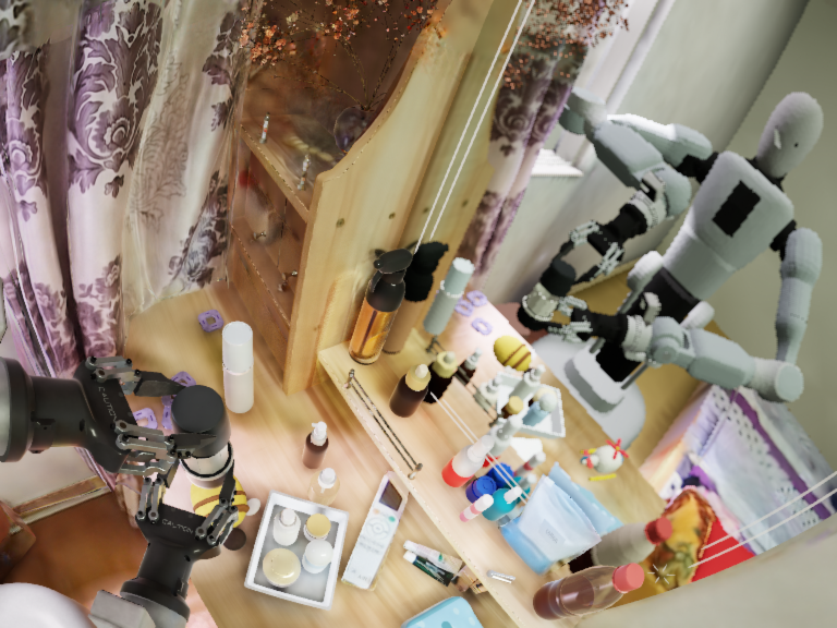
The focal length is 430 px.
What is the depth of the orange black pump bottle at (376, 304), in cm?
59.0
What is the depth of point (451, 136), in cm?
44.2
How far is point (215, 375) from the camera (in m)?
0.656
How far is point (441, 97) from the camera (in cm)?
41.3
